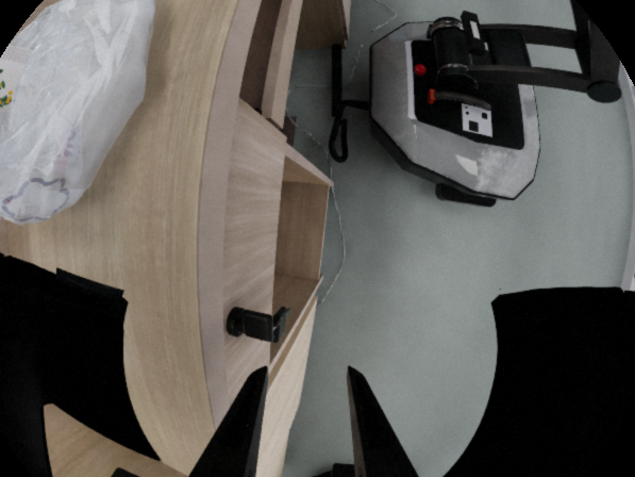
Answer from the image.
<question>Tell me the distance from the viewpoint to the white shopping bag at column 56, row 141. Measure in cm. No need to be exact.</question>
<answer>~6 cm</answer>
<question>How far does the surface at column 211, row 312 lie from the point of view of this shot, in cm? No need to be exact.</question>
<answer>~11 cm</answer>
<question>Q: distance between the white shopping bag at column 56, row 141 and the surface at column 264, row 166, in cm? No need to be exact.</question>
<answer>~15 cm</answer>
<question>Find the distance between the surface at column 264, row 166 and the camera. Measure in cm. No need to be exact.</question>
<answer>~20 cm</answer>
<question>Estimate the distance that separates the surface at column 341, row 176 and the surface at column 535, row 236. Measure in cm. No need to be exact.</question>
<answer>~77 cm</answer>
